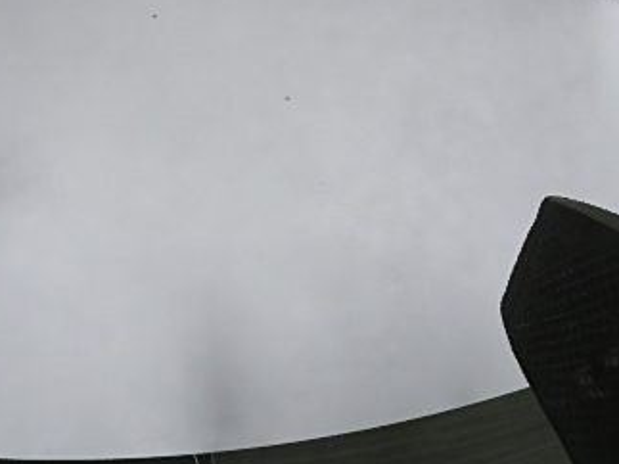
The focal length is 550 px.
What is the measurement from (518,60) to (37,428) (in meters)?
0.309

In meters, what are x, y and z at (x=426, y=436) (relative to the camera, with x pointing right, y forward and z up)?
(0.227, 0.991, -0.387)

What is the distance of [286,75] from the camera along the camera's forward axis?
264mm

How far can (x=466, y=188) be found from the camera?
0.269 metres

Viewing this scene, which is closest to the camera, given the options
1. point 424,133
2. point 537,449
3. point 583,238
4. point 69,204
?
point 583,238

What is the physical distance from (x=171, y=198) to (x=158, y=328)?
0.196 ft

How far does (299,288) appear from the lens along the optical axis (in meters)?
0.249

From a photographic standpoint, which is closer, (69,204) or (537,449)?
(69,204)

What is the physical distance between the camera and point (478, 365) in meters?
0.256

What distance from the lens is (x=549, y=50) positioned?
29.1 centimetres

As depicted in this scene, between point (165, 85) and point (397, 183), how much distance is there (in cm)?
12.2

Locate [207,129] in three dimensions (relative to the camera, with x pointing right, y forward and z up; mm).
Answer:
(-48, 254, 48)

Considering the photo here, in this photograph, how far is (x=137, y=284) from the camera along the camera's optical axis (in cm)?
23.9

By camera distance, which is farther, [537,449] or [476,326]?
[537,449]

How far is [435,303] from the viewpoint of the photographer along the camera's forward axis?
258 mm

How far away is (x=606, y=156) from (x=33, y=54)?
0.319 metres

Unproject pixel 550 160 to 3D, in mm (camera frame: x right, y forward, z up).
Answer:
(131, 279, 34)

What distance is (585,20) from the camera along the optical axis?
0.300 m

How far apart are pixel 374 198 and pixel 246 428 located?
0.396 feet

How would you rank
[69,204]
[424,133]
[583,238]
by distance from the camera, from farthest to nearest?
[424,133] → [69,204] → [583,238]

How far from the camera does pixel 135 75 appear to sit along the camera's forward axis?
0.253 meters

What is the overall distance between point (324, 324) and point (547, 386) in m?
0.181
